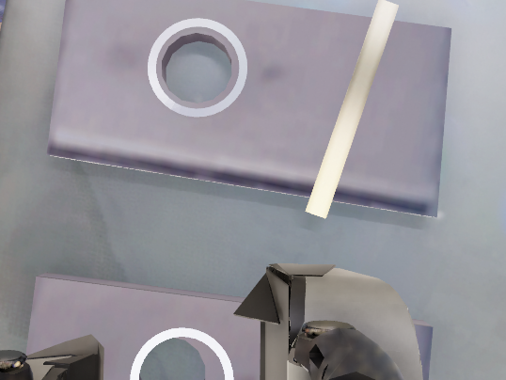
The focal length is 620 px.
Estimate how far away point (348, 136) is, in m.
0.16
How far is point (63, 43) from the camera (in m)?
0.17
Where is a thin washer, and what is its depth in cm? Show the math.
Pixel: (176, 106)
Opposite edges: (147, 67), (247, 67)
Span in pixels = 247 - 147 = 100 px
True span ≈ 2.6 cm
Distance from the camera = focal length * true span / span in pixels = 620 * 2.6 / 100 = 16.1 cm
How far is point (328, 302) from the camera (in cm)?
10.1
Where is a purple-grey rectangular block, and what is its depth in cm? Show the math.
Pixel: (95, 96)
Opposite edges: (57, 68), (341, 107)
Span in pixels = sqrt((341 - 57)^2 + (107 - 68)^2) = 287 px
True span ≈ 7.6 cm
Distance from the camera = focal length * true span / span in pixels = 620 * 7.6 / 287 = 16.4 cm
